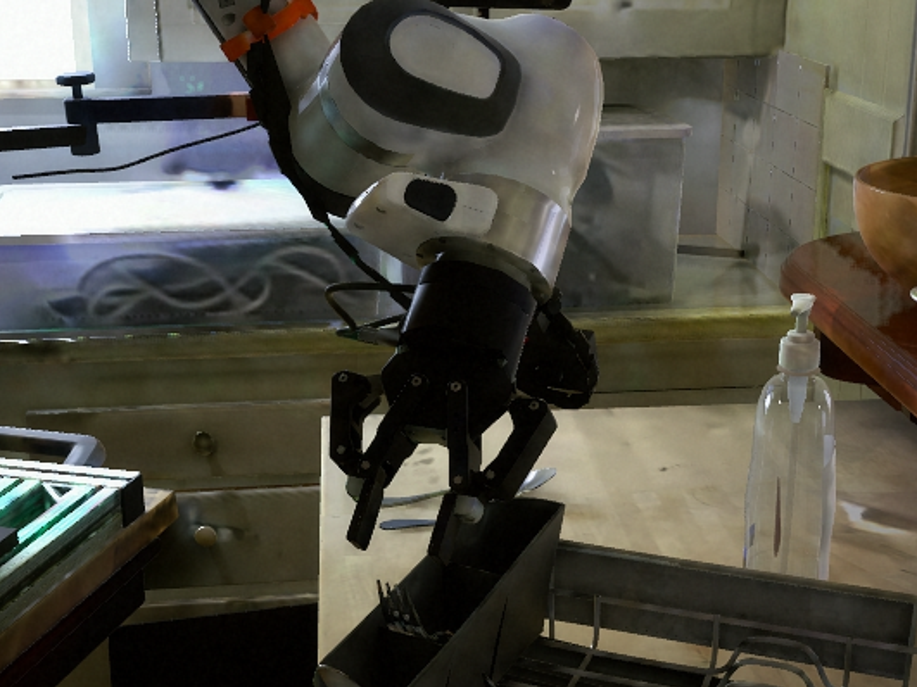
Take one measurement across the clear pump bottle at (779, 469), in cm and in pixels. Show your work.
Actual span ≈ 6.6 cm
Edges: (749, 467), (835, 475)
Span in pixels = √((835 − 749)² + (475 − 467)²) = 86 px
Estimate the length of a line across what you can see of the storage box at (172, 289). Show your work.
Actual span ≈ 11.6 cm
Edges: (171, 241), (174, 324)
Span in pixels = √((174 − 171)² + (324 − 241)²) = 83 px
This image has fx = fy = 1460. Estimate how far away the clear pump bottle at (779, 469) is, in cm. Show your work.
Distance = focal length × actual span ÷ span in pixels = 1460 × 6.6 ÷ 86 = 112.0 cm
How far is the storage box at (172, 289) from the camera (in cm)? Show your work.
Distance = focal length × actual span ÷ span in pixels = 1460 × 11.6 ÷ 83 = 204.0 cm
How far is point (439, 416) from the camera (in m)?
0.850
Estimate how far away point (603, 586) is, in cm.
103.2
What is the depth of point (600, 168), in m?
2.066
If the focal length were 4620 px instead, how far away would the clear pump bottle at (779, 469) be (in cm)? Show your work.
Distance = focal length × actual span ÷ span in pixels = 4620 × 6.6 ÷ 86 = 354.6 cm
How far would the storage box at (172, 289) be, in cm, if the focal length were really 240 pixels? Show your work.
Distance = focal length × actual span ÷ span in pixels = 240 × 11.6 ÷ 83 = 33.5 cm
